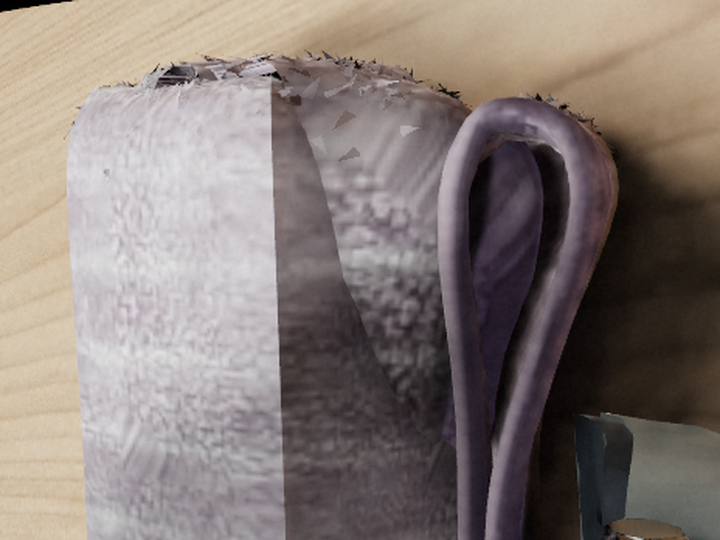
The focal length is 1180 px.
Q: How far back from the lens is the surface at 371,16?
A: 409 mm B: 195 mm C: 1791 mm D: 856 mm
A: B
Q: In terms of distance from the camera, by what margin does the surface at 24,526 exceed the surface at 143,214?
A: 130 mm B: 283 mm C: 60 mm
A: A
Q: Where along the depth axis is the surface at 126,56, counting from the camera?
A: 622 mm B: 248 mm C: 392 mm D: 986 mm
A: B
Q: From the camera's point of view, is the surface at 342,208 or the surface at 36,337 farther away?
A: the surface at 342,208 B: the surface at 36,337
A: B
Q: Along the viewing direction, how far away is the surface at 176,231?
A: 158 mm B: 281 mm
A: A
Q: For the log: distance between the surface at 24,526 and the surface at 126,56?
A: 60 mm B: 123 mm C: 29 mm D: 254 mm
A: B
